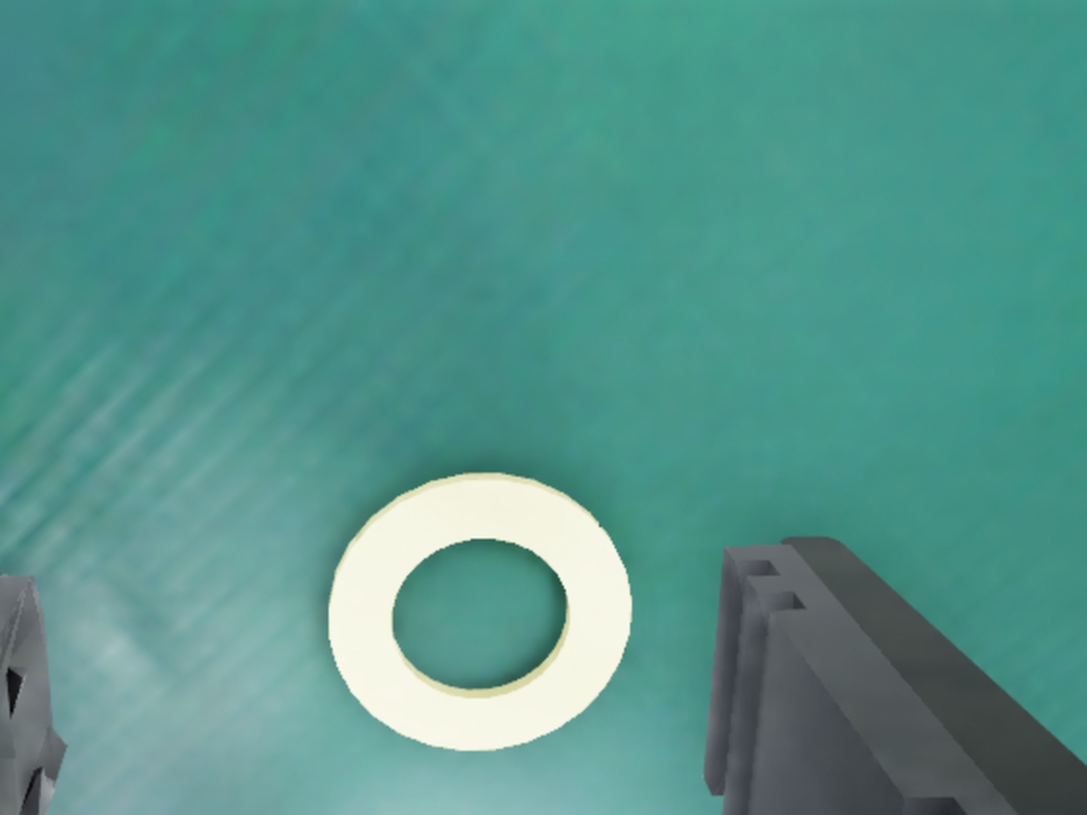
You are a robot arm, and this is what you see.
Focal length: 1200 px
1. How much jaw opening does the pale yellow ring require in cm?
2.4 centimetres
